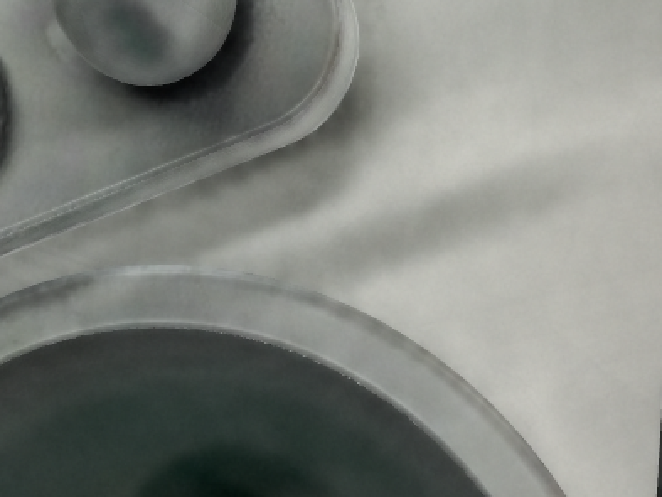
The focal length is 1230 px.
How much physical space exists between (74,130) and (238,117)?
28mm

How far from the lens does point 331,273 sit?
218mm

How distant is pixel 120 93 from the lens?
203 mm

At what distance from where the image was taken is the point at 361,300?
217 mm

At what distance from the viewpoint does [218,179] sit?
220 mm

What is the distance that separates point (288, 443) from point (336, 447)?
1.1 cm

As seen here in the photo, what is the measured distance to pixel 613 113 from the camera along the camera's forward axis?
21.2 centimetres

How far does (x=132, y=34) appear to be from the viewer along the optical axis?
17.8cm

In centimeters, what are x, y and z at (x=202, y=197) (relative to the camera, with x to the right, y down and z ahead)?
(-2.3, -0.9, 22.1)

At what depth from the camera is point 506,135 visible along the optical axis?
214 millimetres

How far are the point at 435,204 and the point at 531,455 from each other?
4.5 cm

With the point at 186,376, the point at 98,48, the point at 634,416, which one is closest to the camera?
the point at 98,48

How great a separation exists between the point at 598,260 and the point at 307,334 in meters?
0.051

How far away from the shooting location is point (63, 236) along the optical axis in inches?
8.81

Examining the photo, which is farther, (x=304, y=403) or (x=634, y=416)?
(x=304, y=403)

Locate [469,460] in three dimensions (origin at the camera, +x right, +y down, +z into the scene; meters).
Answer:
(0.023, 0.036, 0.214)
